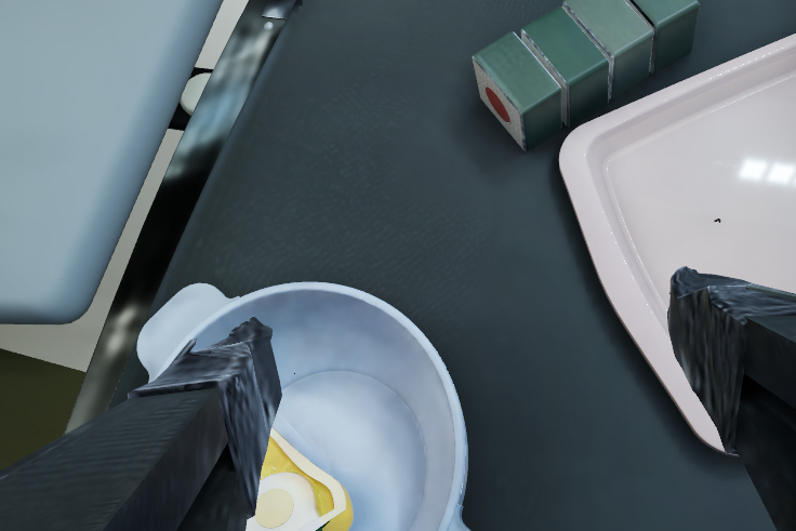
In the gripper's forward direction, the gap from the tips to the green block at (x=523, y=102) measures 8.0 in.
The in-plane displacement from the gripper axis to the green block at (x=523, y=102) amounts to 1.9 in right and 1.6 in down.
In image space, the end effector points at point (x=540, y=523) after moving down.
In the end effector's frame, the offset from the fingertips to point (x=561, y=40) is 2.6 in right, 0.8 in down and 8.8 in forward.
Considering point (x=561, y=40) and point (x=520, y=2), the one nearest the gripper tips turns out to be point (x=561, y=40).
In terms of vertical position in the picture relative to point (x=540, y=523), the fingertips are further up.
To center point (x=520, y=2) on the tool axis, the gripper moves 2.3 in right and 0.8 in down.
